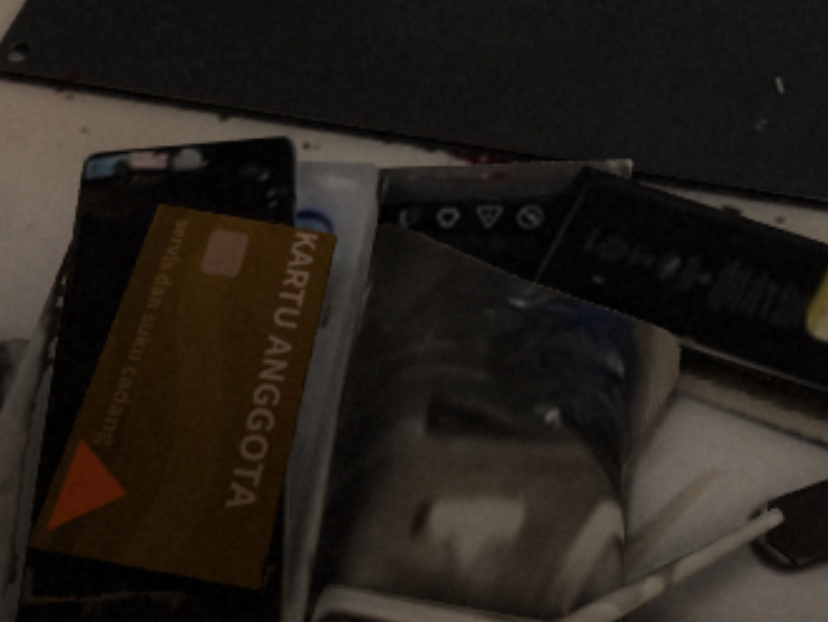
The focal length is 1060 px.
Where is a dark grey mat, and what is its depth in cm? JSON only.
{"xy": [570, 39], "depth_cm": 36.8}
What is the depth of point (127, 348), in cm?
26.7
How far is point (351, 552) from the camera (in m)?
0.274
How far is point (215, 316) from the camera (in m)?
0.269
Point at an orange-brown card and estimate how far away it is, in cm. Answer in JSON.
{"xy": [215, 351], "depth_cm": 26.4}
